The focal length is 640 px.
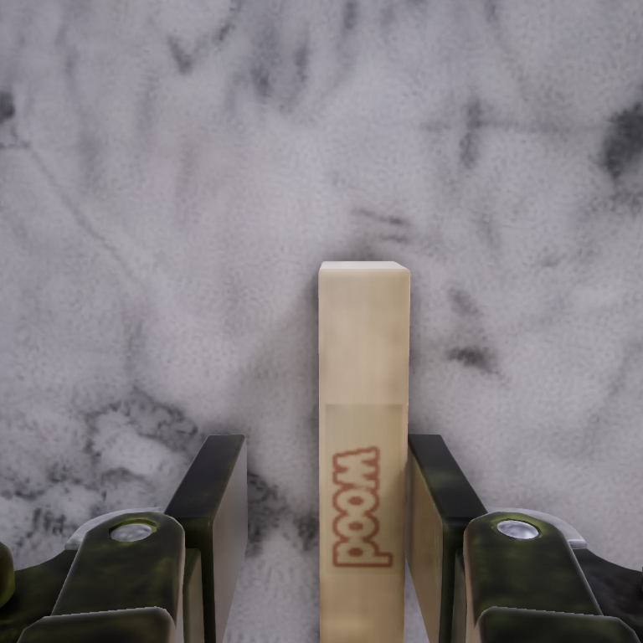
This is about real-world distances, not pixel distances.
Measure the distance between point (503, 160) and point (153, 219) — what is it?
7.0 centimetres

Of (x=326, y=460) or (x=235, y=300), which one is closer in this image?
(x=326, y=460)

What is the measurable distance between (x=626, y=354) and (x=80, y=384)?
0.367 feet

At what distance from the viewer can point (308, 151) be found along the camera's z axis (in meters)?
0.124

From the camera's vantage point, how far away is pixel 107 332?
0.130 metres

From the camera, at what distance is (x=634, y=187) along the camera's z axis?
0.124 metres

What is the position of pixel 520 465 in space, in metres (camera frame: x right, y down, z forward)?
(0.041, 0.030, 0.132)

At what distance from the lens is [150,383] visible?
0.432 feet

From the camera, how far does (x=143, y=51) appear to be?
0.401 ft

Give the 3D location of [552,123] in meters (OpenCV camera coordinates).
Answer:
(0.044, -0.038, 0.122)

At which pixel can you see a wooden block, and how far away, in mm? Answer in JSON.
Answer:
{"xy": [372, 527], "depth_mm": 108}

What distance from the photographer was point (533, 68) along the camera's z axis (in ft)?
0.397

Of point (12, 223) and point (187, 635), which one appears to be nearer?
point (187, 635)

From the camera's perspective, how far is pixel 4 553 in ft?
0.227

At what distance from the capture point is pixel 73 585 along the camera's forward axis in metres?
0.061

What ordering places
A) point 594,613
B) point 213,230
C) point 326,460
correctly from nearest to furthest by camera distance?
1. point 594,613
2. point 326,460
3. point 213,230

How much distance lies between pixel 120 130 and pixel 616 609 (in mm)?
113

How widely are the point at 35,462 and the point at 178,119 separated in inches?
3.05
